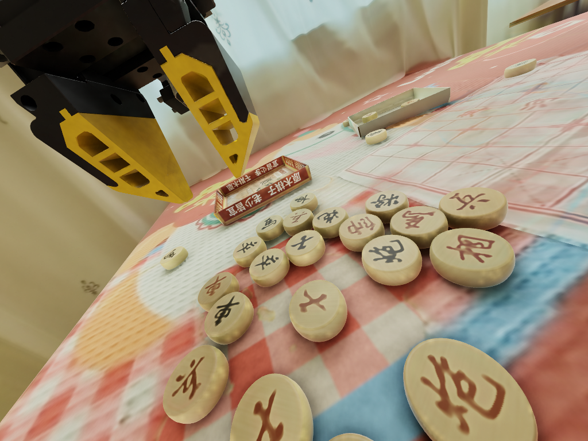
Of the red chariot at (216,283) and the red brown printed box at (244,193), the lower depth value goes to the red chariot.
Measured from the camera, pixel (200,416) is 8 centimetres away.
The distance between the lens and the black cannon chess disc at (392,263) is 9 centimetres.
